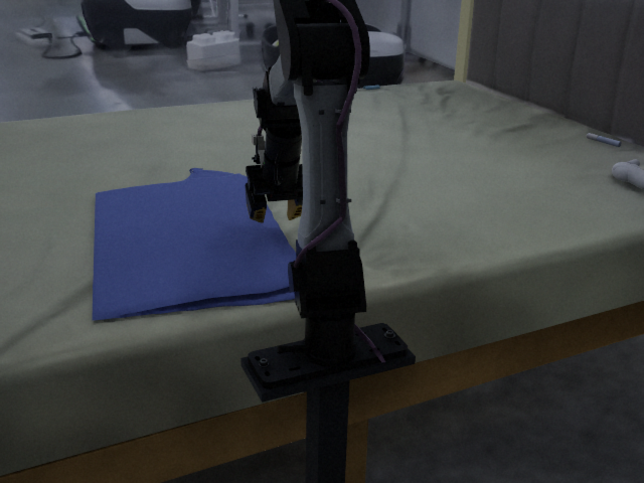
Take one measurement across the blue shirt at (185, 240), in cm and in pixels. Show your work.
True span ≈ 31.2 cm
Edges: (93, 249), (281, 231)
Apparent span = √((281 − 93)² + (249 − 231)²) = 189 px
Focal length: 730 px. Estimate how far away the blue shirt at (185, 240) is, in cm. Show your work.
Distance = focal length × true span / apparent span = 730 × 31.2 / 189 = 120.5 cm
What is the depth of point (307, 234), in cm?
85.9
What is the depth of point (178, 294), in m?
1.052
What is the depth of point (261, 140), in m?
1.223
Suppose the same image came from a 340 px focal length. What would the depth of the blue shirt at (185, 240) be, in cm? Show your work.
Distance = focal length × true span / apparent span = 340 × 31.2 / 189 = 56.1 cm
